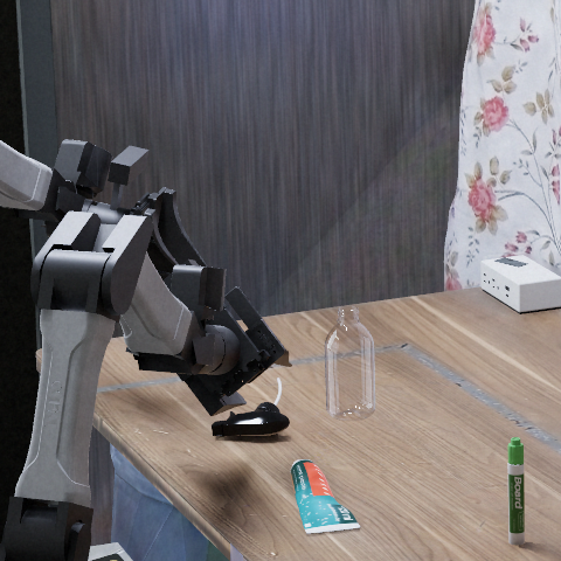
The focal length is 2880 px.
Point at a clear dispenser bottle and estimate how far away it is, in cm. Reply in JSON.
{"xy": [346, 404], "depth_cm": 355.0}
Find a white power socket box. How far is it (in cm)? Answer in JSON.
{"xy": [538, 291], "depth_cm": 398.7}
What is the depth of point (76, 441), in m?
2.914
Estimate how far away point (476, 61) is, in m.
4.149
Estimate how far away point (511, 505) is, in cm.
313.8
